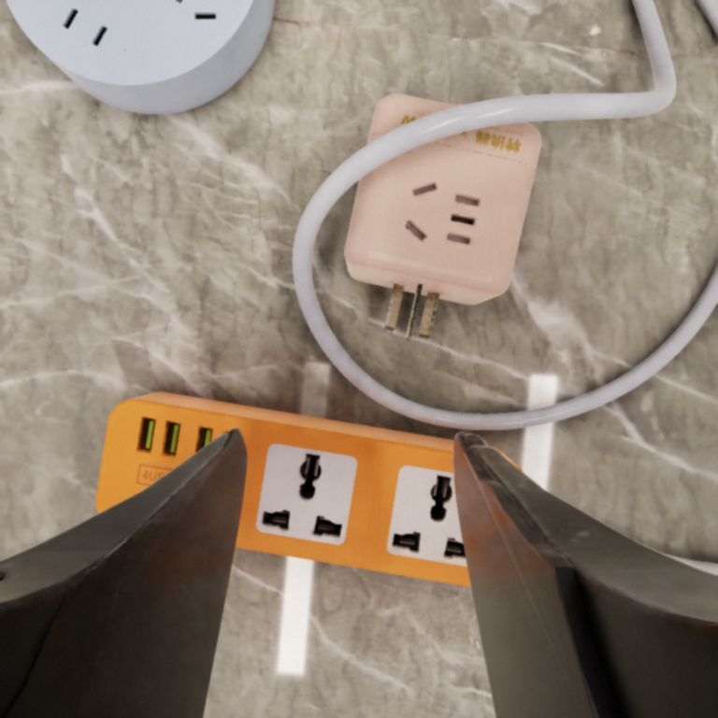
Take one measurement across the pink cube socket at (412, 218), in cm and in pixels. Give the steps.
True size ≈ 5.6 cm
Edge pixels: (353, 205), (518, 243)
Size in the image = √((518 − 353)² + (243 − 205)²) = 169 px
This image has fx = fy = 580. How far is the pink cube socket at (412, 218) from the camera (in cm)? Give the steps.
Distance = focal length × true size ÷ size in the image = 580 × 5.6 ÷ 169 = 19.2 cm
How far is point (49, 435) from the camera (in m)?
0.248
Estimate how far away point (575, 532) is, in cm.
8.5
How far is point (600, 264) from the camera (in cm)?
24.4
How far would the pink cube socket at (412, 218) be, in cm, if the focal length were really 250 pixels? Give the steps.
Distance = focal length × true size ÷ size in the image = 250 × 5.6 ÷ 169 = 8.3 cm
